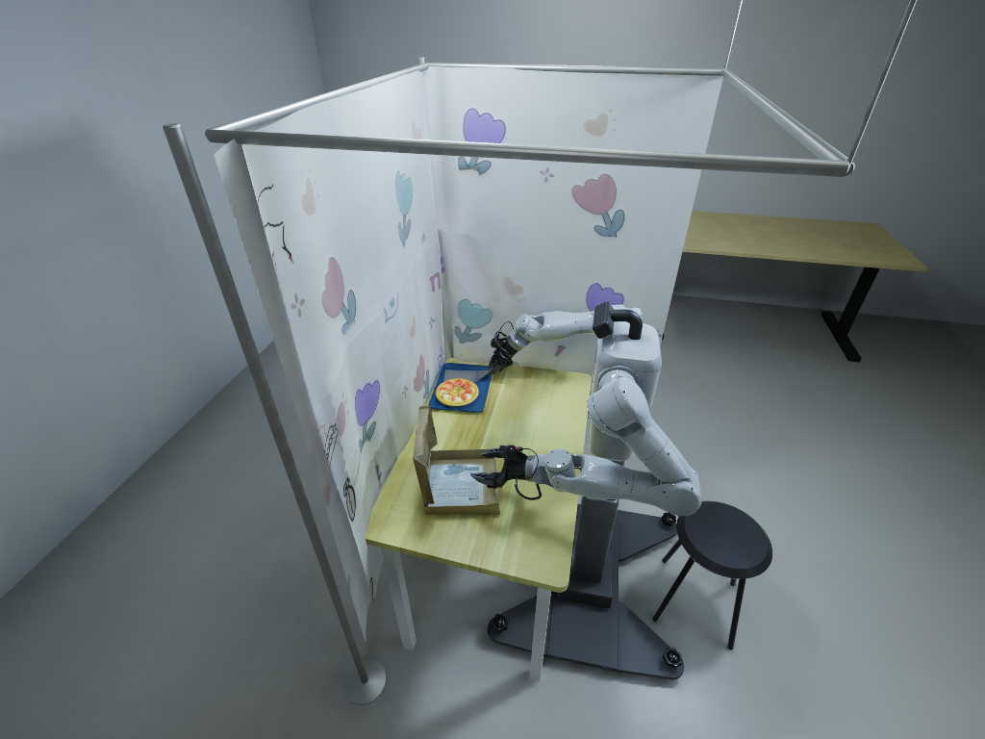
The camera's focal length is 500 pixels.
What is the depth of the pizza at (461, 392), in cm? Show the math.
Actual size ≈ 16.9 cm
Endpoints: (435, 392), (478, 392)
Size in pixels = 478 - 435 = 43 px
Distance from the camera = focal length × actual size / size in pixels = 500 × 16.9 / 43 = 196.5 cm
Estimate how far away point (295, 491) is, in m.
1.194
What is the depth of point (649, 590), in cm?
211.7
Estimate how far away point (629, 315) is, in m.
1.332
